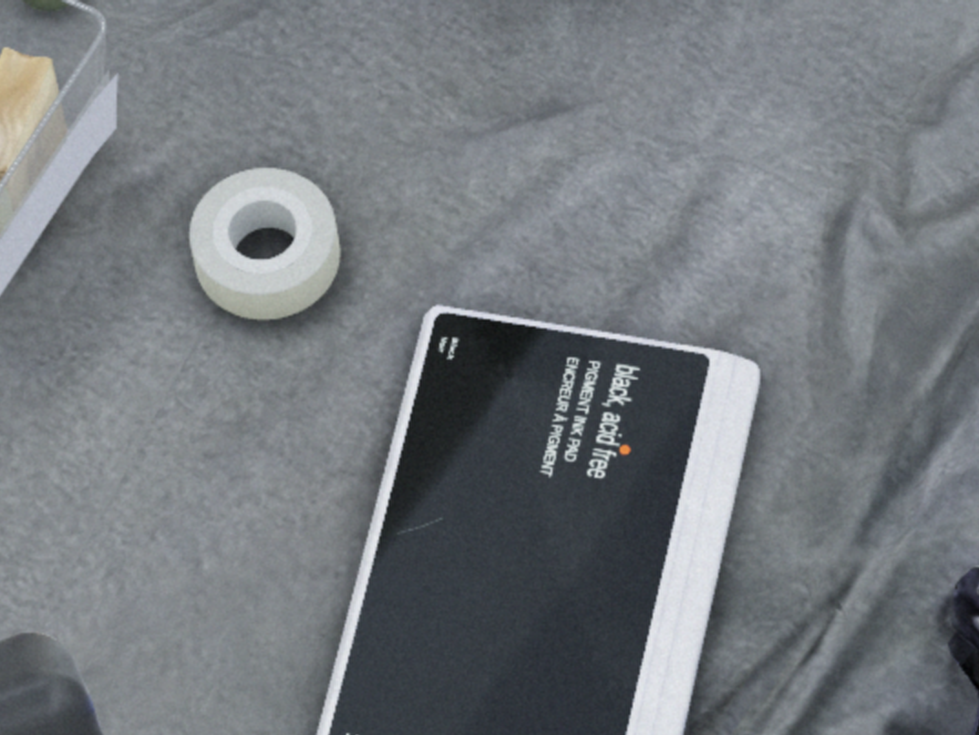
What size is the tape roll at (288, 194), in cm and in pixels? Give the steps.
Real size ≈ 5.7 cm
Edge pixels: (264, 167), (264, 319)
Apparent size = 319 - 167 = 152 px
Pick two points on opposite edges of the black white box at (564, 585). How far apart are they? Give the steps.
Real size ≈ 12.3 cm
Edge pixels: (366, 542), (709, 617)
Apparent size = sqrt((709 - 366)^2 + (617 - 542)^2) = 351 px
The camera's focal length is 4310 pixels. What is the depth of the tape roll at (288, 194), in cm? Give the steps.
Distance from the camera = focal length * real size / apparent size = 4310 * 5.7 / 152 = 161.6 cm
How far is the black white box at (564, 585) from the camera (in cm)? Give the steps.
Distance from the camera = focal length * real size / apparent size = 4310 * 12.3 / 351 = 151.0 cm
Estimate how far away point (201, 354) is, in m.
1.568
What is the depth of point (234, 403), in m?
1.556
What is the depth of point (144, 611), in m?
1.521
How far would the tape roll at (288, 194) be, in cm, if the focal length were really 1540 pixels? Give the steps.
Distance from the camera = focal length * real size / apparent size = 1540 * 5.7 / 152 = 57.8 cm
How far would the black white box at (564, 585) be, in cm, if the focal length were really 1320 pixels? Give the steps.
Distance from the camera = focal length * real size / apparent size = 1320 * 12.3 / 351 = 46.3 cm
